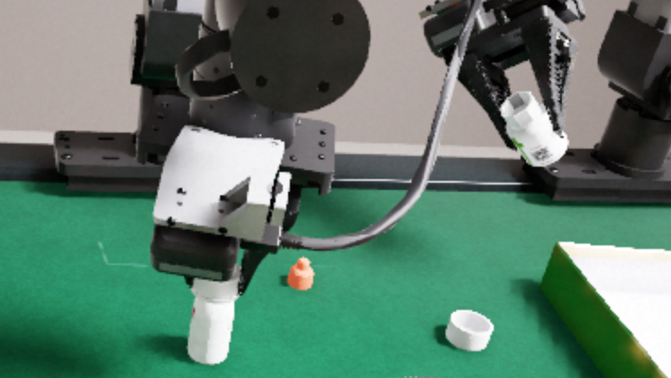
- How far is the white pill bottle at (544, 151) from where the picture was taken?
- Somewhere near 68.7 cm.
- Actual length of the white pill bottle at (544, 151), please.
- About 6.0 cm.
